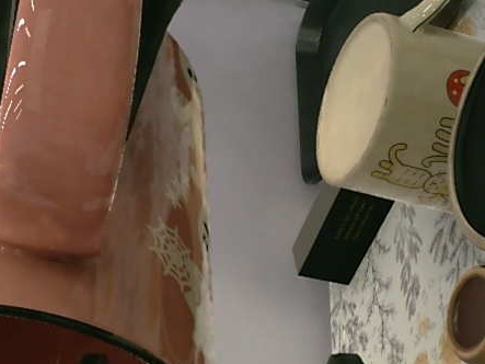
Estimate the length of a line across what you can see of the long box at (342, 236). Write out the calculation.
Real size ~ 5.9 cm
Edge pixels: (305, 218), (368, 248)
Size in pixels = sqrt((368 - 305)**2 + (248 - 218)**2) = 70 px
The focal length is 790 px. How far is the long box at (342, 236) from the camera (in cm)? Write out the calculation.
Depth = focal length * real size / size in pixels = 790 * 5.9 / 70 = 66.6 cm
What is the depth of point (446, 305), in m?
0.528
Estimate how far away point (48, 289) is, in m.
0.125
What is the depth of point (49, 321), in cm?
12.3
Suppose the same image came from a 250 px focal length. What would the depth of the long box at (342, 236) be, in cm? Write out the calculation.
Depth = focal length * real size / size in pixels = 250 * 5.9 / 70 = 21.1 cm
